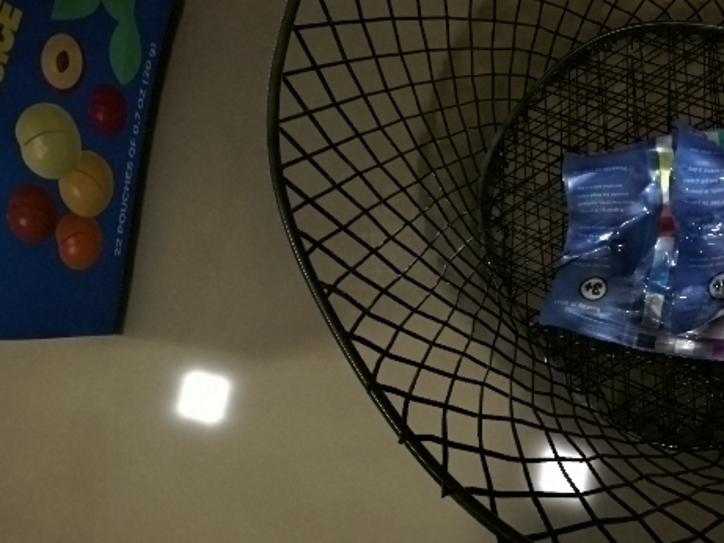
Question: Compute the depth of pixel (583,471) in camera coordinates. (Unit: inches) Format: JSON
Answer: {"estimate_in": 8.9}

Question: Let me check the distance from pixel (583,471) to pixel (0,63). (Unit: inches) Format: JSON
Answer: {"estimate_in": 9.9}

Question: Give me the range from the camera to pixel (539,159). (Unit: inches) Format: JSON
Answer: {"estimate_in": 9.9}

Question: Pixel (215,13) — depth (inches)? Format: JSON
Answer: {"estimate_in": 12.7}

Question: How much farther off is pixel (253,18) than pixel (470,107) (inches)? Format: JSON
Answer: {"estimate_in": 1.9}

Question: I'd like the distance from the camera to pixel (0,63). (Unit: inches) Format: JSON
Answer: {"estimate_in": 9.9}

